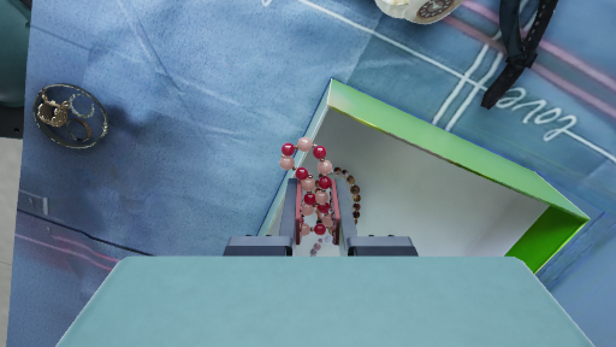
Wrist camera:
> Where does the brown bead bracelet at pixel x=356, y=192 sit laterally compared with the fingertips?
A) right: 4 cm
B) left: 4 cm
A
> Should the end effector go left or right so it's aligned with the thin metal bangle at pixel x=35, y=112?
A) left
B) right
A
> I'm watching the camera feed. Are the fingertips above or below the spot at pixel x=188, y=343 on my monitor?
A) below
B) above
B
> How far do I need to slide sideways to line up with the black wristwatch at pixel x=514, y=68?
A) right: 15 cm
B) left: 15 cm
A
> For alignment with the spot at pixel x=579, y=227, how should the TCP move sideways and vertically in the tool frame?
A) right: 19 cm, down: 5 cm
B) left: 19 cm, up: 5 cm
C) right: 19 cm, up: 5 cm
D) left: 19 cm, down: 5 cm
A
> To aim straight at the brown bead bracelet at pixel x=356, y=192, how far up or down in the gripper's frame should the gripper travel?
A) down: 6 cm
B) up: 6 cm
A
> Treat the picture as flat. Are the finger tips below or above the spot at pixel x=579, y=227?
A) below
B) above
B
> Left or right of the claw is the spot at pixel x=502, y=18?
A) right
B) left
A
